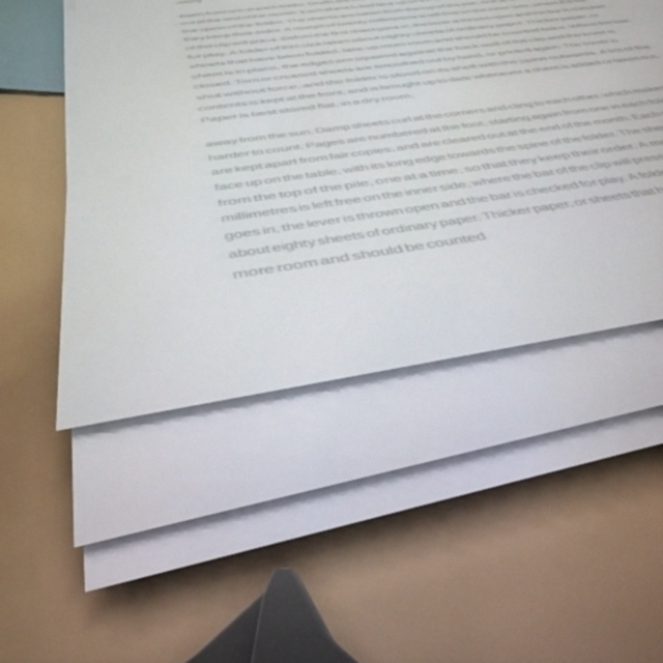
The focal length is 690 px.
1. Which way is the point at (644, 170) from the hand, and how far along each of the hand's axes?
Right 0.084 m, up 0.063 m, forward 0.084 m.
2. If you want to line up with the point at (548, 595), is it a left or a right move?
Right.
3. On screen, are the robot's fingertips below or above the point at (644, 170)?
Below.
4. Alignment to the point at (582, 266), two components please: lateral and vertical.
Right 0.059 m, up 0.044 m.
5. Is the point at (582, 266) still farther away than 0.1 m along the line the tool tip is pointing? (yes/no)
No.
